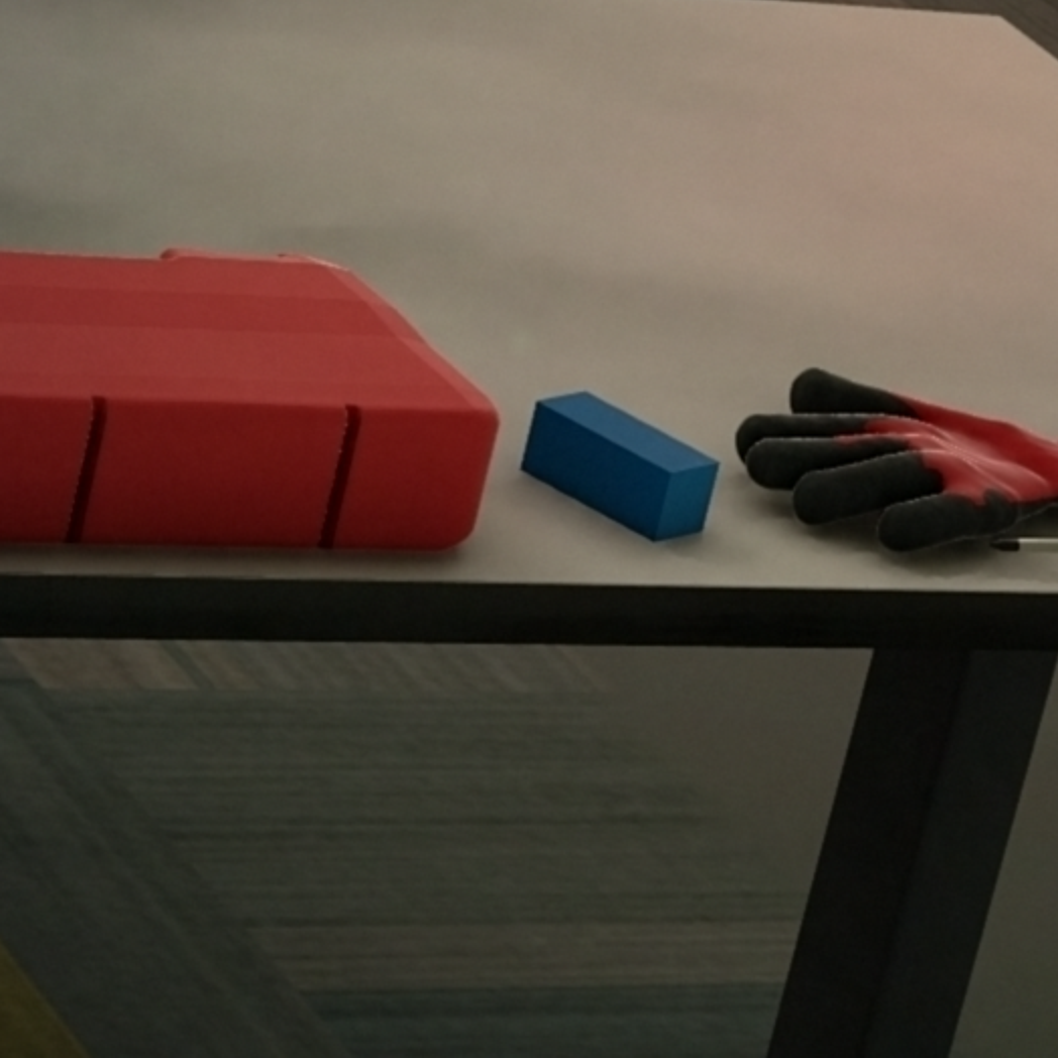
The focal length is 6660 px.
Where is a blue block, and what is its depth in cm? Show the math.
Position in the image: (622, 467)
Edges: (531, 419), (706, 512)
Size in the image = √((706 − 531)² + (512 − 419)²) = 198 px
Real size ≈ 9.2 cm
Distance = focal length × real size ÷ size in the image = 6660 × 9.2 ÷ 198 = 309.5 cm
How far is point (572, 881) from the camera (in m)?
4.46
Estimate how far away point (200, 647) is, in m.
4.67
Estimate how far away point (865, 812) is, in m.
3.59
